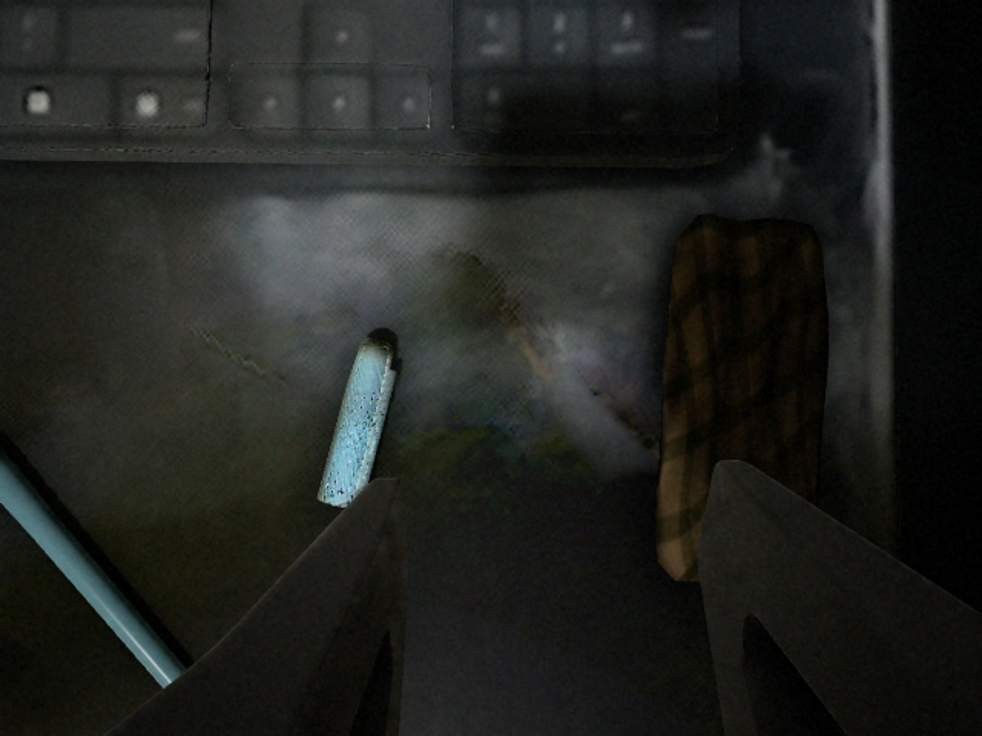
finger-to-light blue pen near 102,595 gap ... 20 centimeters
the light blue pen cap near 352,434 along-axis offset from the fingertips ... 12 centimeters
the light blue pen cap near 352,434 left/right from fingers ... left 5 centimeters
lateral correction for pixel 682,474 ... right
